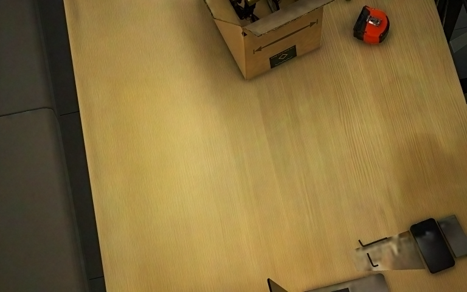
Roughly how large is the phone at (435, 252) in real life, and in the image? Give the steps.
Real span ≈ 11.8 cm
Opposite edges: (420, 221), (444, 270)
Span in pixels = sqrt((444 - 420)^2 + (270 - 221)^2) = 55 px
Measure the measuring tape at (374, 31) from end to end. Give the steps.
Real span ≈ 8.5 cm
Opposite edges: (366, 42), (378, 9)
Span in pixels = sqrt((378 - 366)^2 + (42 - 9)^2) = 35 px
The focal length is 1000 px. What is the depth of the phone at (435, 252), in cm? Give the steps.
Distance from the camera = focal length * real span / span in pixels = 1000 * 11.8 / 55 = 214.5 cm
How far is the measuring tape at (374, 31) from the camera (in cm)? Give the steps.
Distance from the camera = focal length * real span / span in pixels = 1000 * 8.5 / 35 = 242.9 cm
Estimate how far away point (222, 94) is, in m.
2.383
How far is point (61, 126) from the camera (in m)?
3.490
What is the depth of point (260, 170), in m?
2.306
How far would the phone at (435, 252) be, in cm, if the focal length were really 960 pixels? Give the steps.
Distance from the camera = focal length * real span / span in pixels = 960 * 11.8 / 55 = 206.0 cm
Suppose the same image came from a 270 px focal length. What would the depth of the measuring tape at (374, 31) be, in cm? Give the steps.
Distance from the camera = focal length * real span / span in pixels = 270 * 8.5 / 35 = 65.6 cm
